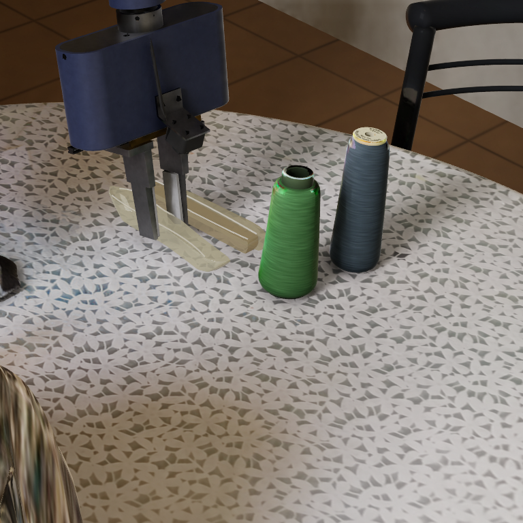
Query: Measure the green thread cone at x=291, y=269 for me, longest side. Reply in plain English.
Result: That's around 0.11 meters.
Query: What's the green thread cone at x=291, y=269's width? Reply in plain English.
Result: I'd put it at 0.04 meters.
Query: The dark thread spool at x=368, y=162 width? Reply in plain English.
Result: Roughly 0.04 meters.
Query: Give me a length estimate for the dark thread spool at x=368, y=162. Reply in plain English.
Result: Roughly 0.13 meters at its longest.
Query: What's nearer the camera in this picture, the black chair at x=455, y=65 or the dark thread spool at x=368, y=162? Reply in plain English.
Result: It looks like the dark thread spool is nearer.
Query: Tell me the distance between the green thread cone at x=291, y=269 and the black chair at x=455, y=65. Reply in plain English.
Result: That's roughly 0.45 meters.
